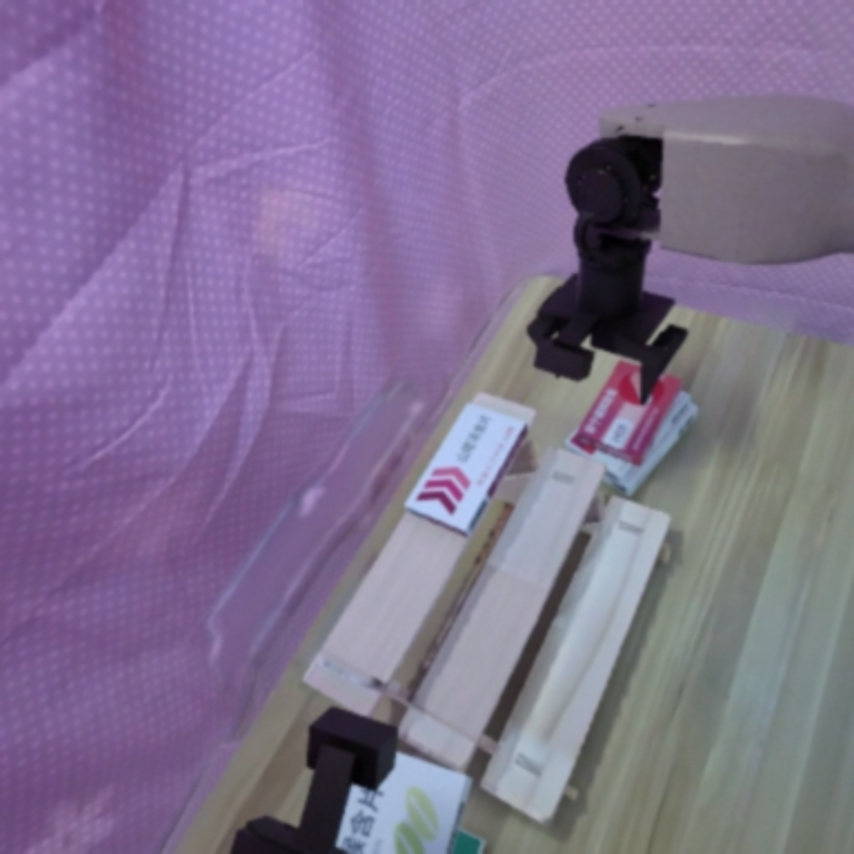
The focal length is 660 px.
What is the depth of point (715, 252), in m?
0.474
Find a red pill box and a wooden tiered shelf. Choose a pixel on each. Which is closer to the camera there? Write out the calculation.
Red pill box: pixel (632, 432), depth ≈ 70.6 cm
Wooden tiered shelf: pixel (586, 623), depth ≈ 62.5 cm
Depths: 62.5 < 70.6
Closer: wooden tiered shelf
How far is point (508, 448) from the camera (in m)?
0.589
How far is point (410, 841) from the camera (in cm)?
42.0
